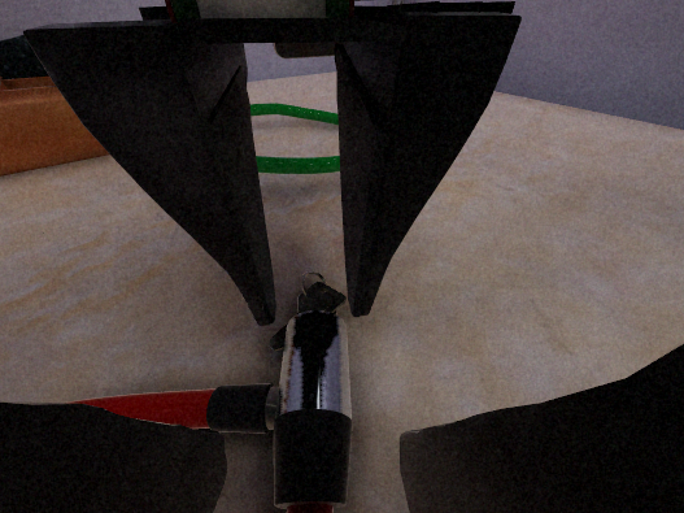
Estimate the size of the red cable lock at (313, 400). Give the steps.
Real size ~ 5.7 cm
Endpoints: (313, 310), (313, 503)
Apparent size = 503 - 310 = 193 px
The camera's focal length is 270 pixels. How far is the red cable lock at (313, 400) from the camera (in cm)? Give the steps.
Distance = focal length * real size / apparent size = 270 * 5.7 / 193 = 8.0 cm
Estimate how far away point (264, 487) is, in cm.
8.7
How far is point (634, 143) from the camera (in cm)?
32.0
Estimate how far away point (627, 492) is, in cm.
1.7
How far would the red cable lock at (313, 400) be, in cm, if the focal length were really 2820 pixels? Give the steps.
Distance = focal length * real size / apparent size = 2820 * 5.7 / 193 = 83.3 cm
